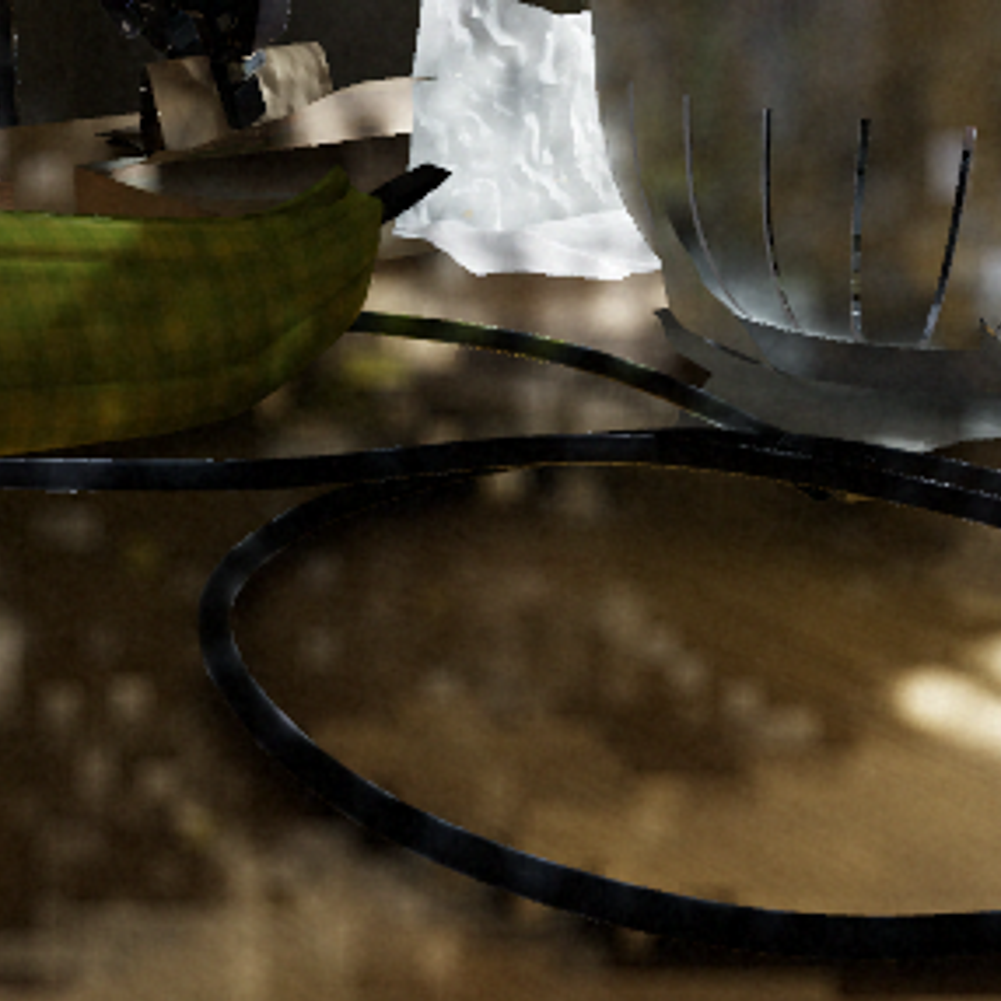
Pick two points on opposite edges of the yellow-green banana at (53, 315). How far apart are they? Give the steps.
True size ≈ 6.8 cm
Endpoints: (52, 210), (55, 447)
Size in the image = √((55 - 52)² + (447 - 210)²) = 237 px
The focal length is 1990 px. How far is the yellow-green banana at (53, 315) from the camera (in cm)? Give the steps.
Distance = focal length · true size / size in the image = 1990 · 6.8 / 237 = 57.1 cm
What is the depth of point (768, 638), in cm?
45.4
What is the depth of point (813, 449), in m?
0.545
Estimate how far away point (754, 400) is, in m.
0.606
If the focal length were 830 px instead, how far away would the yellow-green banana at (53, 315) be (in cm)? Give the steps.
Distance = focal length · true size / size in the image = 830 · 6.8 / 237 = 23.8 cm
